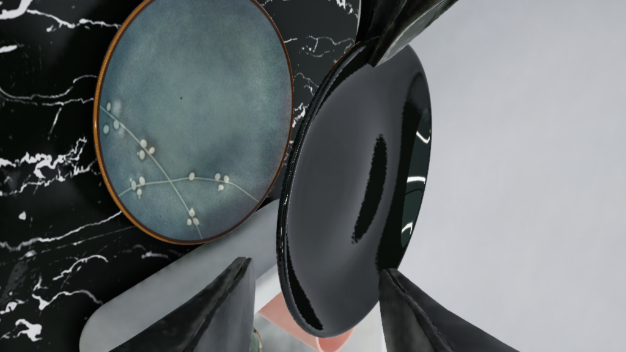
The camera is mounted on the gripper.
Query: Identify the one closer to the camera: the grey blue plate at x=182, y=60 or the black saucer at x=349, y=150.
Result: The black saucer
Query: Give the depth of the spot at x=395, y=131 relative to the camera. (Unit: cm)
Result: 27.3 centimeters
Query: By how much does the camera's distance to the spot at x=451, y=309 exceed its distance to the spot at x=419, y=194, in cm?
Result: 30.9 centimeters
